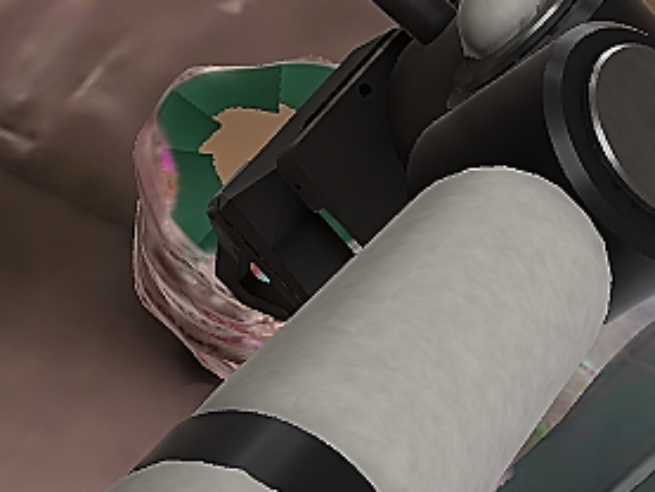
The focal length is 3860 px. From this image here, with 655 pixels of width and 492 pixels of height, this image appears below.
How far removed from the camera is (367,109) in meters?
1.065

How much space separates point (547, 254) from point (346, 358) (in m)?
0.070

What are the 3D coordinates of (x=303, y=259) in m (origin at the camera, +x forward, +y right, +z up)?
(1.073, -0.007, -0.004)

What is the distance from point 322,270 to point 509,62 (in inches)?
5.37

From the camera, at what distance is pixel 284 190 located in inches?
42.00

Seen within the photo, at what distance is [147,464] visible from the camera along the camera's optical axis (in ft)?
2.603

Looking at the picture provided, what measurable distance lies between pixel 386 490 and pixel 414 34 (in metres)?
0.278

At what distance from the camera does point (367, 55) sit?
1075 mm

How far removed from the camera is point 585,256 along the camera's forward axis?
2.871ft

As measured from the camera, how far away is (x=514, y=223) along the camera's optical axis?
2.843 feet

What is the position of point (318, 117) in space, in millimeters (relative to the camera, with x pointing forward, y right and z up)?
(1063, -3, 35)

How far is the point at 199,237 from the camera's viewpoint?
115.8cm

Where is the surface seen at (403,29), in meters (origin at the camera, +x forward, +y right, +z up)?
(1.075, 0.021, 0.060)

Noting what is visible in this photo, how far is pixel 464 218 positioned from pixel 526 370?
40 millimetres

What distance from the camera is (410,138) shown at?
1.057 m

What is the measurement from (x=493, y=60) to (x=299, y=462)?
7.95 inches

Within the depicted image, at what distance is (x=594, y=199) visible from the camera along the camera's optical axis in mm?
885
